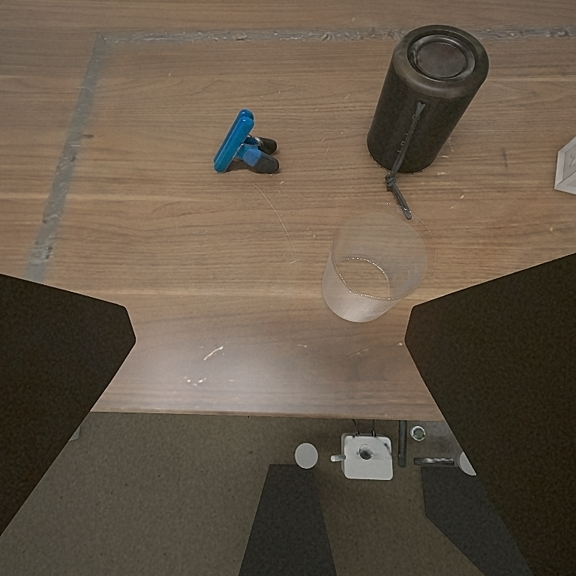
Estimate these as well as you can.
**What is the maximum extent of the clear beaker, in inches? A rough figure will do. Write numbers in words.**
four inches

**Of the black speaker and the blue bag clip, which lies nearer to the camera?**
the black speaker

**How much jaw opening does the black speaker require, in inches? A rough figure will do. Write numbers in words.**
three inches

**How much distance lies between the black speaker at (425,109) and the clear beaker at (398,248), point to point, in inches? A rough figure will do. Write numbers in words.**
five inches

